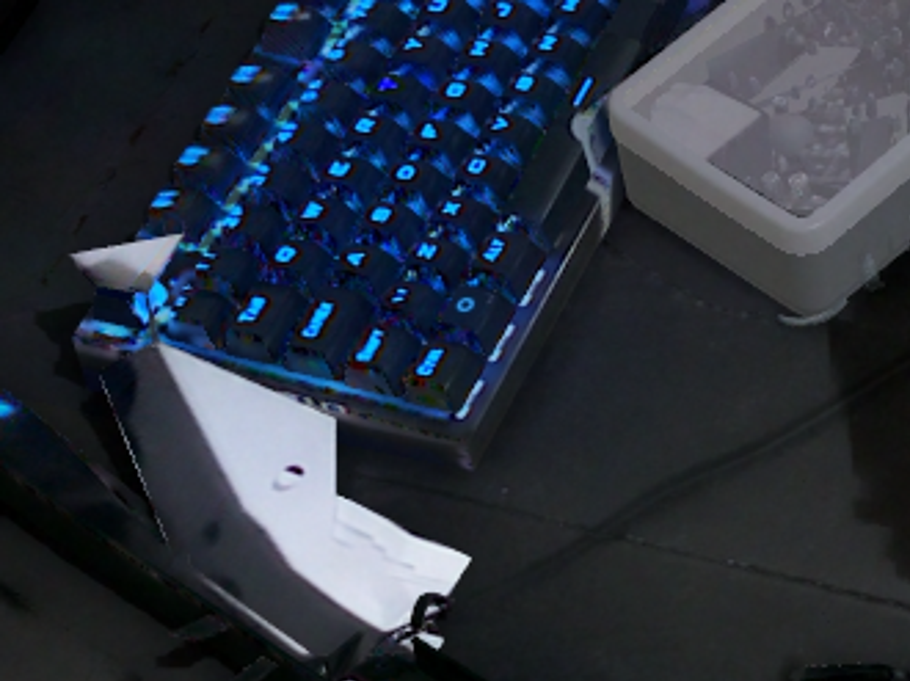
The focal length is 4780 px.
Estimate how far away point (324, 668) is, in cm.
139.5
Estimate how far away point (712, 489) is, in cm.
143.3
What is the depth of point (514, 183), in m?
1.489
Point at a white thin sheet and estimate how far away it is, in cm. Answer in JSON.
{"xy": [268, 530], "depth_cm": 142.8}
